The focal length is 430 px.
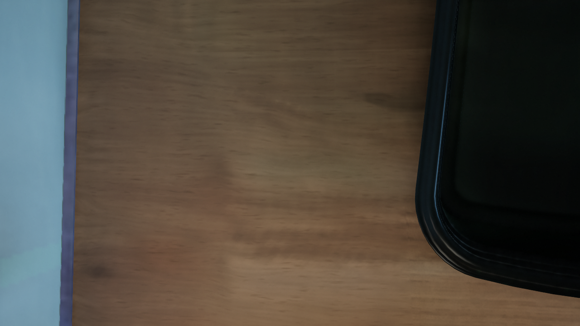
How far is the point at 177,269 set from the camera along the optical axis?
0.234 m

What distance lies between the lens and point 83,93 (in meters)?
0.241

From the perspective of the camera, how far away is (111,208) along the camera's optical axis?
0.778 ft

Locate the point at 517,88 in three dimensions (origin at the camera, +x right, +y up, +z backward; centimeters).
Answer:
(11.8, 3.9, -22.4)

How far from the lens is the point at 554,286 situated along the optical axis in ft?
0.563

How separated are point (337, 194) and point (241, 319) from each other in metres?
0.084

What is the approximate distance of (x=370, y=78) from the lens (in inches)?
9.12

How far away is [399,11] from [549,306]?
172 millimetres

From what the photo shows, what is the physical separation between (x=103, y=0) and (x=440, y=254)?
22.0cm

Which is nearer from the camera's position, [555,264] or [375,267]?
[555,264]

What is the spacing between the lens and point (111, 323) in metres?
0.235

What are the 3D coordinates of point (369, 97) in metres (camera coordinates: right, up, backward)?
(0.043, 0.035, -0.231)

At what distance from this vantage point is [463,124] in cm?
22.5

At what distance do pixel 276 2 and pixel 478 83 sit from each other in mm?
116

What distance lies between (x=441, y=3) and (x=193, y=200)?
0.506 ft

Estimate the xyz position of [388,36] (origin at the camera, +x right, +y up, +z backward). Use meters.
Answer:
(0.053, 0.068, -0.232)

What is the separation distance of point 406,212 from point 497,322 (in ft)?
0.237

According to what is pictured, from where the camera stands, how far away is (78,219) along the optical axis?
0.781 feet

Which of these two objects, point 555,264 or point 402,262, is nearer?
point 555,264

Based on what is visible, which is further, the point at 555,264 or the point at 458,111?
the point at 458,111

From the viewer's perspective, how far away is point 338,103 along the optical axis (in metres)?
0.232
